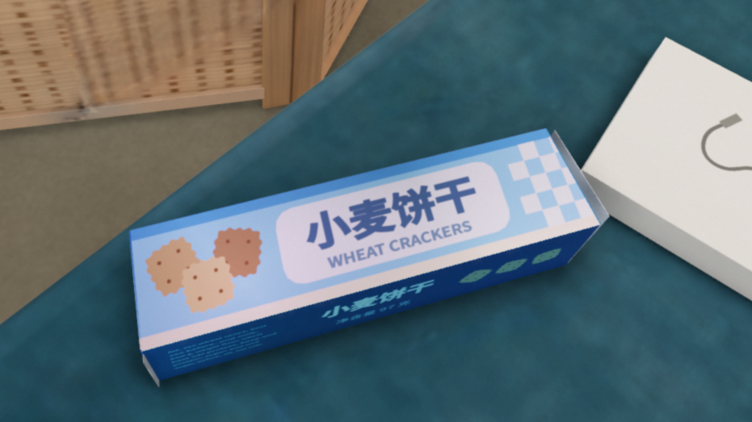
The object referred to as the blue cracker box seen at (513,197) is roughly 8.4 in long.
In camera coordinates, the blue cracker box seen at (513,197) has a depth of 14.2 in.
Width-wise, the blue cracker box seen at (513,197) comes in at 2.8 in.
